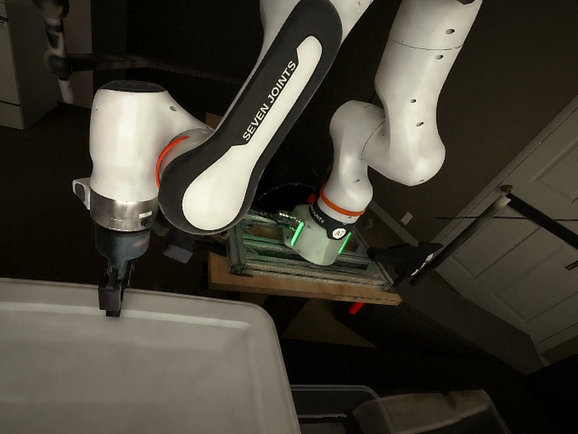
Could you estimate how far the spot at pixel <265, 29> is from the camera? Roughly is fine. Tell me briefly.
26 cm.
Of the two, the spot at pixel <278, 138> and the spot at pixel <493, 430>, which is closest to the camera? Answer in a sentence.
That would be the spot at pixel <278, 138>.
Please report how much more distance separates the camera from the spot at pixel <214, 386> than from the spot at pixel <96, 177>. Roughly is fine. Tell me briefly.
About 10 cm further away.
